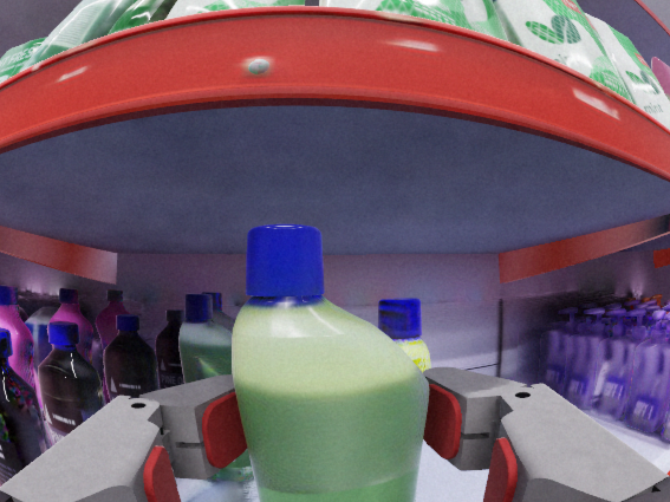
> If I'm looking through this camera, how far away is point x=580, y=18 (centimeters)?
14 cm.
> Which lies at the greater depth: the purple bottle @ x=611, y=388 or point x=548, y=419?
The purple bottle @ x=611, y=388.
> What's the camera's distance to point x=394, y=301 (centimeters)?
20 cm.
> what's the gap in depth from point x=238, y=119 to point x=30, y=351
In centimeters, please.
8 cm.
> between the black bottle @ x=31, y=402 and point x=205, y=298 which is further from camera
Point x=205, y=298.
